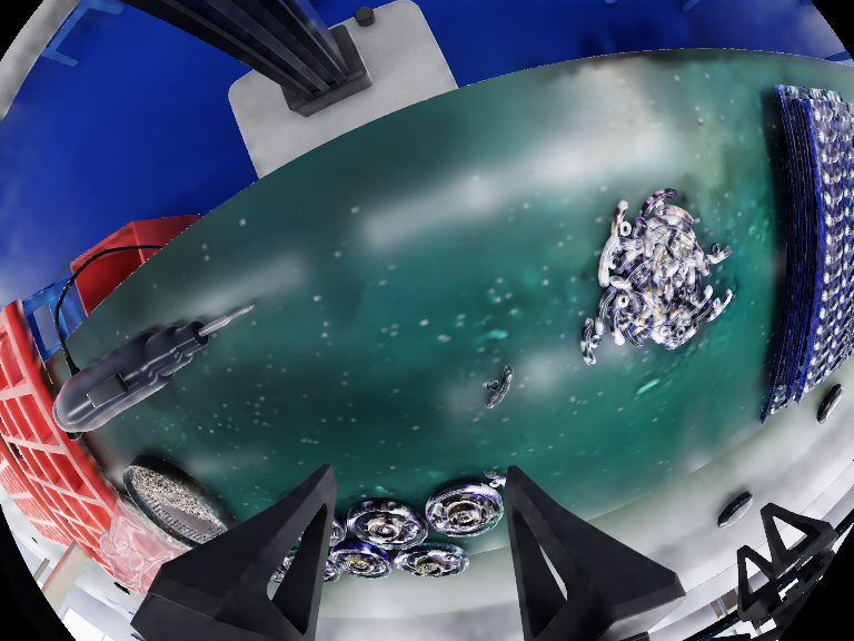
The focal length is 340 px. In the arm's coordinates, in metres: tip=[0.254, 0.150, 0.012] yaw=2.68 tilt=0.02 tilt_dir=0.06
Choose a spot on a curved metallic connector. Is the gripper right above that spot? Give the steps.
Curved metallic connector: at (507, 381)
Going straight down, the gripper lands at: (423, 396)
Error right in the image ≈ 0.040 m
Error up in the image ≈ 0.011 m
Image right, in the arm's axes = (cos(yaw), sin(yaw)) = (cos(2.68), sin(2.68)) = (-0.895, 0.445)
Image up, in the arm's axes = (-sin(yaw), cos(yaw)) = (-0.445, -0.895)
Move = error right * image right + error up * image up = 0.040 * (-0.895, 0.445) + 0.011 * (-0.445, -0.895) = (-0.041, 0.008) m
New position = tip + move = (0.254, 0.150) + (-0.041, 0.008) = (0.213, 0.158) m
Length of the move = sqrt((-0.041)^2 + 0.008^2) = 0.042 m
Lined up (within 0.02 m)? 0.042 >= 0.02, so no
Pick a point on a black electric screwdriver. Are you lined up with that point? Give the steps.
Black electric screwdriver: at (98, 395)
Going straight down, the gripper lands at: (423, 396)
Error right in the image ≈ -0.190 m
Error up in the image ≈ 0.008 m
Image right, in the arm's axes = (cos(yaw), sin(yaw)) = (cos(2.68), sin(2.68)) = (-0.895, 0.445)
Image up, in the arm's axes = (-sin(yaw), cos(yaw)) = (-0.445, -0.895)
Move = error right * image right + error up * image up = -0.190 * (-0.895, 0.445) + 0.008 * (-0.445, -0.895) = (0.166, -0.092) m
New position = tip + move = (0.254, 0.150) + (0.166, -0.092) = (0.420, 0.058) m
Length of the move = sqrt(0.166^2 + (-0.092)^2) = 0.190 m
Lined up (within 0.02 m)? 0.190 >= 0.02, so no
